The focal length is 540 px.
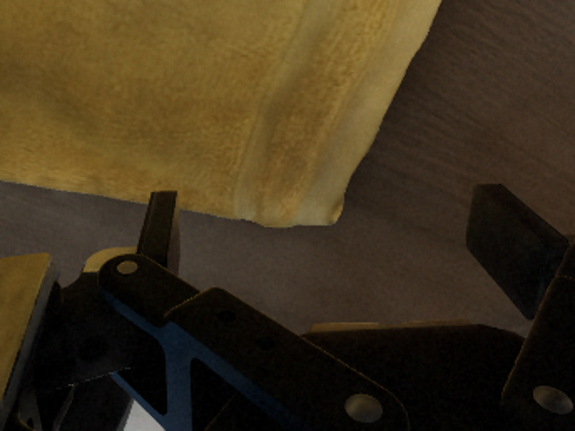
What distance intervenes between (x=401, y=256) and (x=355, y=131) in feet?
0.32

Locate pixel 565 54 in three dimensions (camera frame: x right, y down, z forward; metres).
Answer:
(0.104, -0.062, 0.207)

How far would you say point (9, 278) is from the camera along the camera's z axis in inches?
3.88

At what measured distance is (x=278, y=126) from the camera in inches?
7.52

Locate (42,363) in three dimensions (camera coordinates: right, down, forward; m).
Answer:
(-0.047, 0.028, 0.105)

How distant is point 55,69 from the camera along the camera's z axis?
170mm

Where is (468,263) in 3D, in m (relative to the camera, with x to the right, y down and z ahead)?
(0.087, 0.021, 0.274)

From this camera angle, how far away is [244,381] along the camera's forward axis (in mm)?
83

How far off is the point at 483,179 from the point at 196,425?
0.18 metres

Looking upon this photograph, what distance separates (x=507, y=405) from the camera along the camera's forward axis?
0.08 metres

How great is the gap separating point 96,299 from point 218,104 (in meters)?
0.10

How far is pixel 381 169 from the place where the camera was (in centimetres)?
23.2

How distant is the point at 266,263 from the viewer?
0.26 metres

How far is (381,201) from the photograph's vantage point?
0.24m

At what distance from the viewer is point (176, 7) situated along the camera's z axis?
0.16m

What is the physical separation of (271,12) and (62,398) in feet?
0.39
